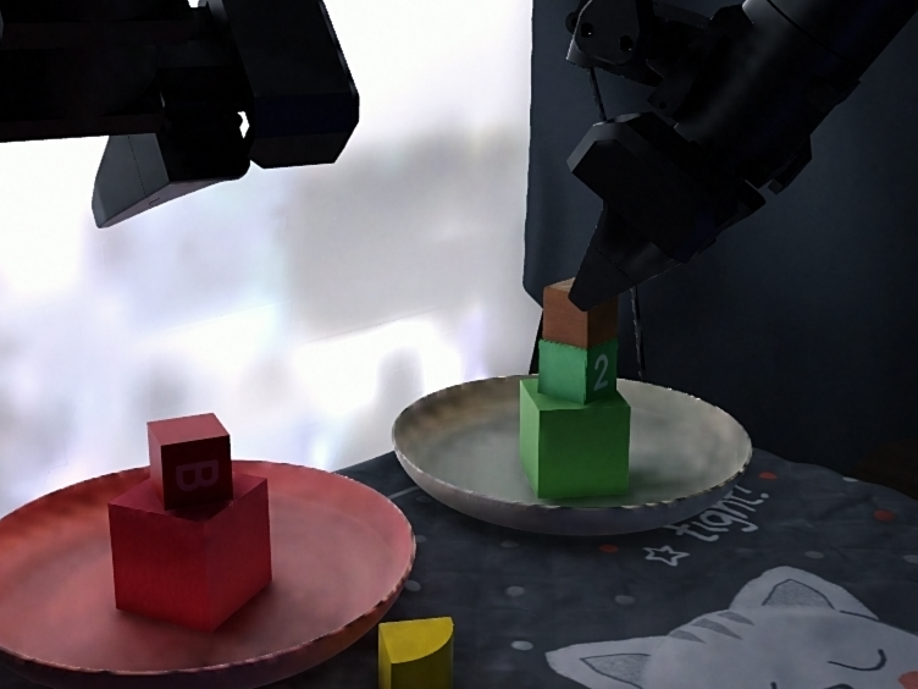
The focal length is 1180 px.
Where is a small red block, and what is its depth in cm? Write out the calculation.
Location: (186, 470)
Edge pixels: (184, 416), (197, 505)
Size in pixels = sqrt((197 - 184)^2 + (505 - 416)^2) = 90 px
True size: about 4.0 cm
Depth = focal length * true size / size in pixels = 1180 * 4.0 / 90 = 52.4 cm
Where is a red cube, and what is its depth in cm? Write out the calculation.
Location: (198, 573)
Edge pixels: (112, 560), (270, 548)
Size in pixels = sqrt((270 - 112)^2 + (560 - 548)^2) = 158 px
True size: about 6.9 cm
Depth = focal length * true size / size in pixels = 1180 * 6.9 / 158 = 51.5 cm
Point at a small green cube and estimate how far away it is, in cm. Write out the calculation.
Location: (570, 371)
Edge pixels: (538, 369), (616, 371)
Size in pixels = sqrt((616 - 538)^2 + (371 - 369)^2) = 78 px
True size: about 4.2 cm
Depth = focal length * true size / size in pixels = 1180 * 4.2 / 78 = 63.5 cm
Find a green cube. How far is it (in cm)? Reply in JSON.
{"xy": [587, 436], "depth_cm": 61.9}
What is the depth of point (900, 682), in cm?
46.8
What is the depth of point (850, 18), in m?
0.460
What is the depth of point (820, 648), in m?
0.487
